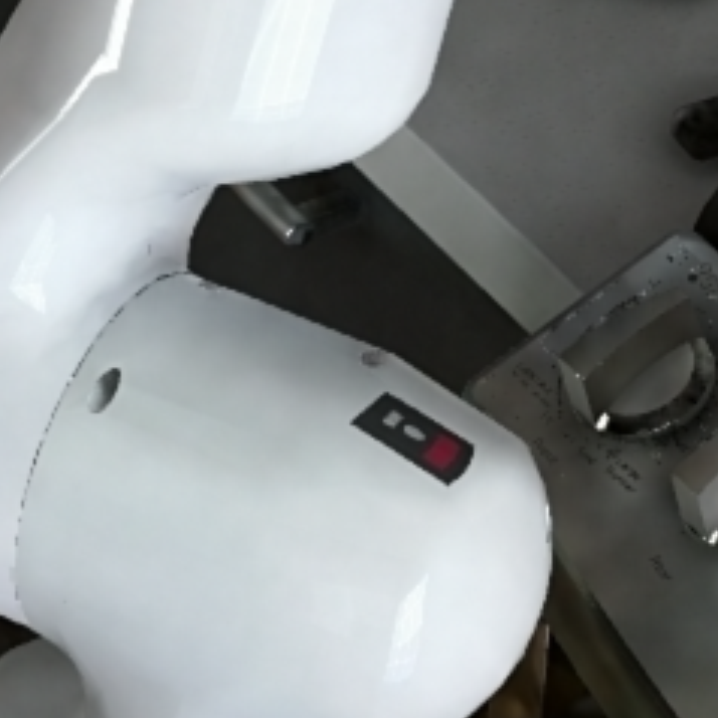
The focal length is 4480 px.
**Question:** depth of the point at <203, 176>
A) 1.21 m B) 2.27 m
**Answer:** A

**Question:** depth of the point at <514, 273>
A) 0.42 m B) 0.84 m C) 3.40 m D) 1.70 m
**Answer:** D

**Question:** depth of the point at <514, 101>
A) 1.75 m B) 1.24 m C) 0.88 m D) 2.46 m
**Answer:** A

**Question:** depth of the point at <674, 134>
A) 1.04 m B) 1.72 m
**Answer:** B

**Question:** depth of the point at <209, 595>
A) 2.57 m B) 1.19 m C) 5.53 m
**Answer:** B

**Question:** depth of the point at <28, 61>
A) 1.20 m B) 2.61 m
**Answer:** A

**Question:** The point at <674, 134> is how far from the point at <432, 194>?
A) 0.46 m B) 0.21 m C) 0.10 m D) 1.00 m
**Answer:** C

